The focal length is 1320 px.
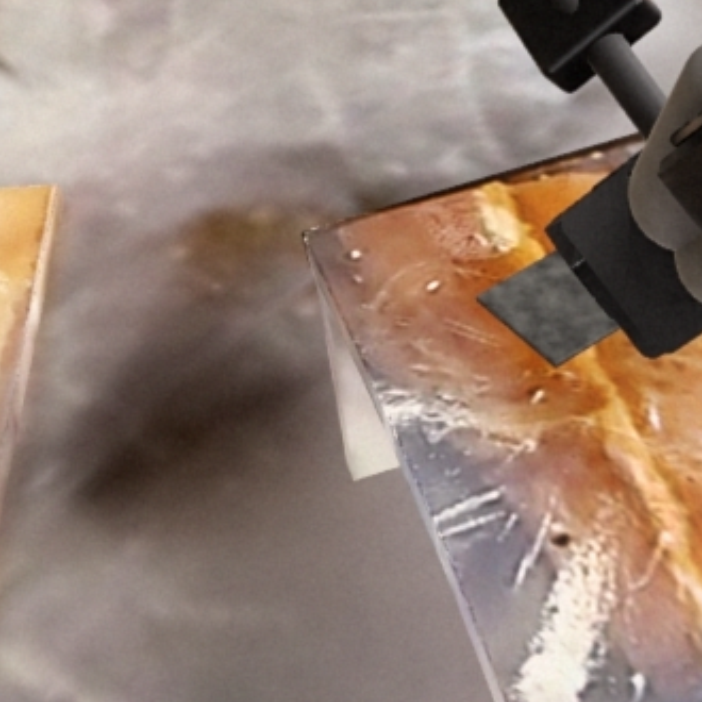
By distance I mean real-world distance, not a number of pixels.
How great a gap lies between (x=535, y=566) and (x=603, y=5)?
237mm

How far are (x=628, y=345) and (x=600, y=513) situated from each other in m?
0.102

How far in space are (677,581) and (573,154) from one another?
0.927 feet

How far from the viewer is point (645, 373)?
64.2 cm

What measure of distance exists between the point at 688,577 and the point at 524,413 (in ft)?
0.366

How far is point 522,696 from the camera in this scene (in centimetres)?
53.2

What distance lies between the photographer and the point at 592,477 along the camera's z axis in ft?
1.979

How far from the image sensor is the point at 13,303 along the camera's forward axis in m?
0.962

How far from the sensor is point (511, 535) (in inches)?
23.06

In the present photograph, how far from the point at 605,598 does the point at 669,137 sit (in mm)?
235

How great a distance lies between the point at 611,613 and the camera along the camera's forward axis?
0.555 metres

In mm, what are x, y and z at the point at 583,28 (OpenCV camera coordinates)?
(79, -110, 467)

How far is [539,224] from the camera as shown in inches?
28.34

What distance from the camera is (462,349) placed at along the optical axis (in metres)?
0.663

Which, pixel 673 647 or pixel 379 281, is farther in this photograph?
pixel 379 281

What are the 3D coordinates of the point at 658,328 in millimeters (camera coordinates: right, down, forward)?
(112, -8, 496)

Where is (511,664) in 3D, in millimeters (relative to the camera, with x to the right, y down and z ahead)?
(65, 128, 542)

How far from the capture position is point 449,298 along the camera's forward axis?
2.259 feet

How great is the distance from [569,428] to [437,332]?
88 millimetres
